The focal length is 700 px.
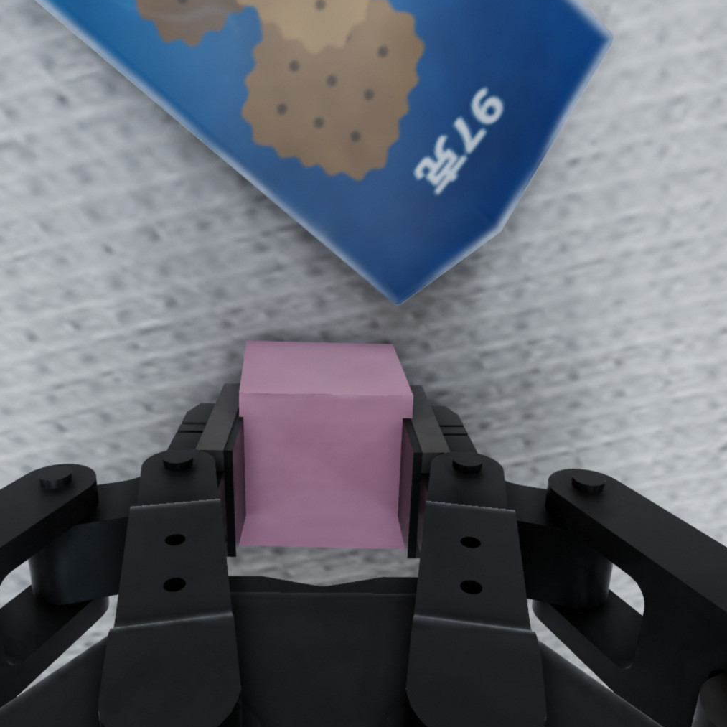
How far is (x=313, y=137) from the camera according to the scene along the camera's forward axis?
4.31 inches

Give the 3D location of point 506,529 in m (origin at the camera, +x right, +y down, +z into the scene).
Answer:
(0.018, 0.021, 0.091)

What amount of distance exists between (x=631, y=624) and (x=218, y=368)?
0.334 ft

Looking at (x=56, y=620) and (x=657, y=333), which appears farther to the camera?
(x=657, y=333)

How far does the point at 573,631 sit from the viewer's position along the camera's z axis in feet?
0.362

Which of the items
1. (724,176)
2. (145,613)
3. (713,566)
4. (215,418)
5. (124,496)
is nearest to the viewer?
(145,613)

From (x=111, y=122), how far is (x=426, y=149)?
0.074 m

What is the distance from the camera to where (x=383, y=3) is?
0.104 meters

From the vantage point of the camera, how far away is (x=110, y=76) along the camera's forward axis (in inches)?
5.63

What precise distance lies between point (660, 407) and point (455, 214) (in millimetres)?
91

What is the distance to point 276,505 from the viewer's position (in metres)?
0.143

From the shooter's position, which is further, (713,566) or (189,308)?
(189,308)

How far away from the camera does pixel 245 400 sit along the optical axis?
0.135m

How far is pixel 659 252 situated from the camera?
163 mm

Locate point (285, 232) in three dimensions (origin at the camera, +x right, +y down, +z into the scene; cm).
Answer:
(-1.8, -2.9, 15.6)

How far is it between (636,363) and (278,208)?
0.093m

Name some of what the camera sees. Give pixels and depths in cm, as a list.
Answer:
- pink cube (348, 486): 14.2 cm

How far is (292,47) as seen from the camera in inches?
4.14
